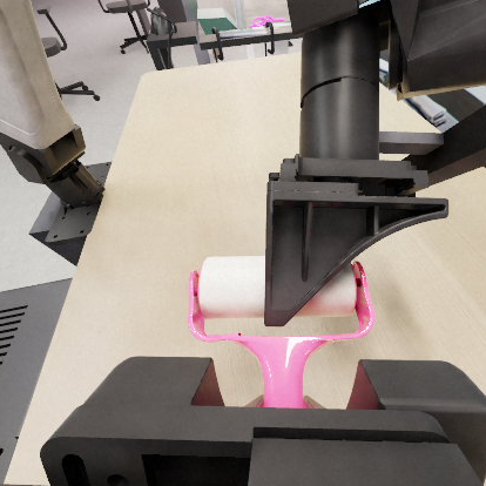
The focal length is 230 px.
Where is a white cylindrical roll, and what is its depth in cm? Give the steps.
Pixel: (218, 279)
Edge pixels: (231, 257), (231, 317)
Size in pixels = 317 − 257 = 60 px
Physical size ≈ 4.0 cm
Depth = focal length × physical size ÷ size in pixels = 230 × 4.0 ÷ 60 = 15.3 cm
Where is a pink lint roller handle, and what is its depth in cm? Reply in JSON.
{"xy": [284, 366], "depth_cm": 12.2}
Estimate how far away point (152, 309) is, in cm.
29.4
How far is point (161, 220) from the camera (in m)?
0.384
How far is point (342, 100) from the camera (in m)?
0.148
